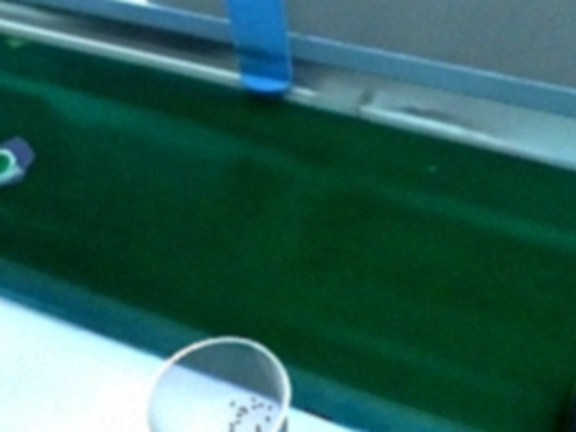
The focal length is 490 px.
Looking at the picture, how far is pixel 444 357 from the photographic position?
313 millimetres

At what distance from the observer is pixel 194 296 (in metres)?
0.381

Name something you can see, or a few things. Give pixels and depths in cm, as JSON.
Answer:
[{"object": "round container", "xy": [183, 409], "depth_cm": 26.9}, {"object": "blue bottle", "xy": [272, 66], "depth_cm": 55.2}]

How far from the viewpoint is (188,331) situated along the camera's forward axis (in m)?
0.357

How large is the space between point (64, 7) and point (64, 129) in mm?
263

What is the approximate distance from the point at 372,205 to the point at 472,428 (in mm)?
218

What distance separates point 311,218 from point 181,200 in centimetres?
11.8

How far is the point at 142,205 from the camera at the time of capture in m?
0.469

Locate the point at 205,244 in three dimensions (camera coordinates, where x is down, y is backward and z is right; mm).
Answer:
(30, -423, -64)

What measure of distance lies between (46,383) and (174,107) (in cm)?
34.3

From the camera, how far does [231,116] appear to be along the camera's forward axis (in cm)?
56.2

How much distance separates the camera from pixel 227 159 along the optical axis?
507 millimetres

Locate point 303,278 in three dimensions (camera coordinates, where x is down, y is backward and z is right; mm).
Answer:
(53, -382, 14)

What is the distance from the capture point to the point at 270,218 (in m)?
0.439

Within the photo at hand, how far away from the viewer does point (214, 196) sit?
468mm
